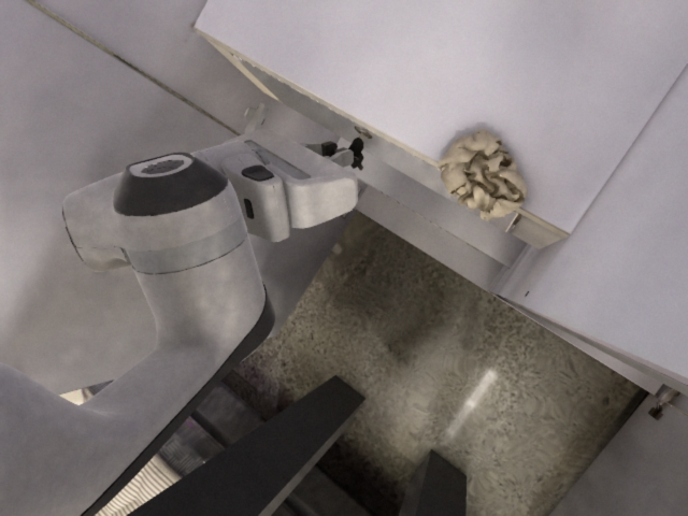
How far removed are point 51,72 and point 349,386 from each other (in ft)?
4.447

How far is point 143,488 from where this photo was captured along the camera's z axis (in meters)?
1.031

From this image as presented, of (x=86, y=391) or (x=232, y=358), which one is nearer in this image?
(x=232, y=358)

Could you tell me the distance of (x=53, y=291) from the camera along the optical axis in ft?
1.934

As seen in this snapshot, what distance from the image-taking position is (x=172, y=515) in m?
0.668

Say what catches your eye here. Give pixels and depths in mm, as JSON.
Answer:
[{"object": "beige cloth", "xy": [505, 194], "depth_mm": 395}]

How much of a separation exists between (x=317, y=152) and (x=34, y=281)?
0.406m

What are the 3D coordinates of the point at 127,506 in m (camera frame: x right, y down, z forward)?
(-0.529, 0.608, 1.036)

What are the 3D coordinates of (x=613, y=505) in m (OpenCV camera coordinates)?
(0.641, 0.590, 1.009)

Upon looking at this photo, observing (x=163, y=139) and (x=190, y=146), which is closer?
(x=163, y=139)

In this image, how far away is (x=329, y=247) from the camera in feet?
4.739

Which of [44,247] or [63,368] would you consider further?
[63,368]

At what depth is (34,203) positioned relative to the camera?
493 mm

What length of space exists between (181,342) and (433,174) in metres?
0.339

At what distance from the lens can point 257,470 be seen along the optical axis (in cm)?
87.3

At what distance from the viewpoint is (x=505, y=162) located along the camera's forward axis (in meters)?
0.413

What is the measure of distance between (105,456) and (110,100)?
0.426 meters

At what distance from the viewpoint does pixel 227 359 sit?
1.124ft
